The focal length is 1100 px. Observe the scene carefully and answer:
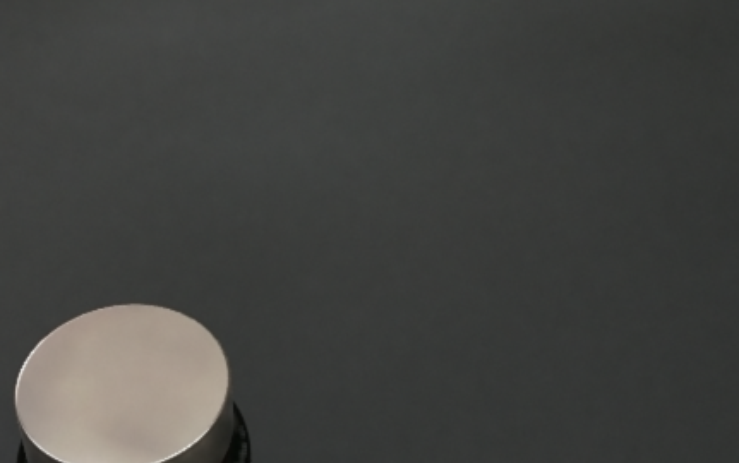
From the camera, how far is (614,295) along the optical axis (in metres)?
0.474

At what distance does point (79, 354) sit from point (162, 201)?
22.5cm

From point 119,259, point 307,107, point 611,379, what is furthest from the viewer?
point 307,107

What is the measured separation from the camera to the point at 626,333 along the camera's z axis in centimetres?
45.9

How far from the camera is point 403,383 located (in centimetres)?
43.4

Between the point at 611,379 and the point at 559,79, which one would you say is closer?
the point at 611,379

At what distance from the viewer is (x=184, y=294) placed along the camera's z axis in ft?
1.516

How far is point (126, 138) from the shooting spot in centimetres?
53.7

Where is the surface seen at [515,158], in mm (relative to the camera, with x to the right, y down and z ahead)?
(71, -36, 540)

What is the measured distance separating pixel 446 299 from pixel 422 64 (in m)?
0.175

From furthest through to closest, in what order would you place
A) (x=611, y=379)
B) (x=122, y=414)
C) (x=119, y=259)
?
(x=119, y=259) → (x=611, y=379) → (x=122, y=414)

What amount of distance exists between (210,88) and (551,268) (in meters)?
0.205

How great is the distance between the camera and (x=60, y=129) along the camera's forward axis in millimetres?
540

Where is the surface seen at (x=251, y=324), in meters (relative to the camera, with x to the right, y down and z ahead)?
(-0.049, 0.038, 0.451)

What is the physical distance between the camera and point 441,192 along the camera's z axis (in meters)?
0.518

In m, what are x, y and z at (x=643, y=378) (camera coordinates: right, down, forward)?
(0.107, 0.057, 0.442)

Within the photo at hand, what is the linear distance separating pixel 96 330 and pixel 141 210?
0.700 ft

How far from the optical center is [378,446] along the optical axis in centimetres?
41.1

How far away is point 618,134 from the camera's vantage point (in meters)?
0.558

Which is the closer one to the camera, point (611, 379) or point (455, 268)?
point (611, 379)

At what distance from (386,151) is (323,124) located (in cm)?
3.8

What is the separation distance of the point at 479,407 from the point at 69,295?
0.175 metres
